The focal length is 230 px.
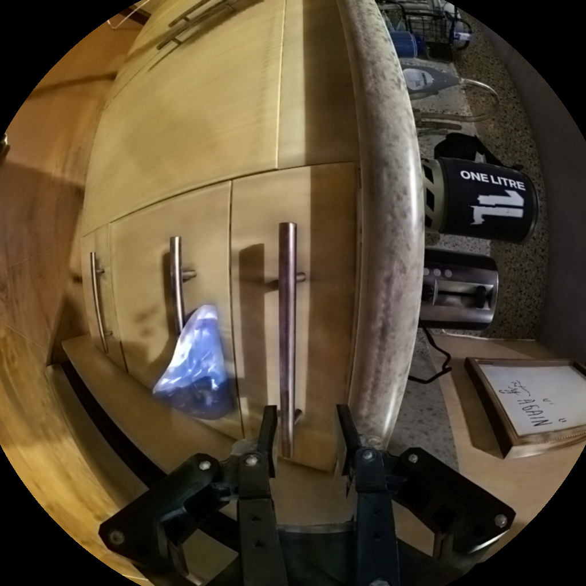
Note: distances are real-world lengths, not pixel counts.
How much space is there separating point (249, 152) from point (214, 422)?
1.048 ft

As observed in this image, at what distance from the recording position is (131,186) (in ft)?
0.896

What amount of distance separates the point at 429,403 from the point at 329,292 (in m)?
0.277

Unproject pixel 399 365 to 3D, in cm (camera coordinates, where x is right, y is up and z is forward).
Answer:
(6.7, -4.6, 12.7)

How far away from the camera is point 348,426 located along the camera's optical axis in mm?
95

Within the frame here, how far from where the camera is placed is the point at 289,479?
19.2cm

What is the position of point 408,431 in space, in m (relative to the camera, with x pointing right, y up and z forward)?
(0.151, -0.180, 0.231)

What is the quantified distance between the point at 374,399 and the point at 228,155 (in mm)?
245

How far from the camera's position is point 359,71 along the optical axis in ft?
0.337

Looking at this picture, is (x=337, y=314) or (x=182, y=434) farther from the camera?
(x=182, y=434)

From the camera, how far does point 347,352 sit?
16.9 cm

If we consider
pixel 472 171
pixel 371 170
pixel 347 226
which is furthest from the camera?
pixel 472 171

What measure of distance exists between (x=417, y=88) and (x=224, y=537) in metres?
1.096

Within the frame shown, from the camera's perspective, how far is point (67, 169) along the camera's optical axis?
1.261ft

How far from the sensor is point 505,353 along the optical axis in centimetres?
42.8

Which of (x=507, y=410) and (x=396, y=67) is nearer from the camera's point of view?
(x=396, y=67)

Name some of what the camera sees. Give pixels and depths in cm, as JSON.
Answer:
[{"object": "blue crumpled plastic bag", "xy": [191, 385], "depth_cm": 20.7}, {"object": "drawer", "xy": [94, 255], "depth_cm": 31.2}, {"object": "small whiteboard", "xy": [524, 398], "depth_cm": 22.6}, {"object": "black container", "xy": [486, 198], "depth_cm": 17.2}]

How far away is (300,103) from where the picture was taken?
153 millimetres
